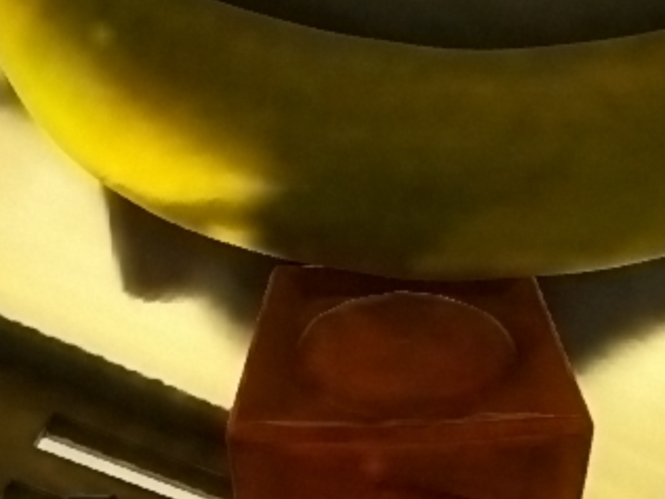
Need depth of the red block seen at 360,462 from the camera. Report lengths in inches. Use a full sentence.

From the lens, the red block seen at 360,462 is about 4.3 inches away.

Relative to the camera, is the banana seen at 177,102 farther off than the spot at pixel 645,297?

no

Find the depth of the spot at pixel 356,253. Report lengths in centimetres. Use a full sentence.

Along the camera's viewing axis, the spot at pixel 356,253 is 10.8 centimetres out.

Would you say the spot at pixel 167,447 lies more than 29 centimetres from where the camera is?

no

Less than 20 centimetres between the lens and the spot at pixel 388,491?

yes

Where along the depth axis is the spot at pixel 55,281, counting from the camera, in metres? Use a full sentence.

Seen from the camera, the spot at pixel 55,281 lies at a depth of 0.158 metres.

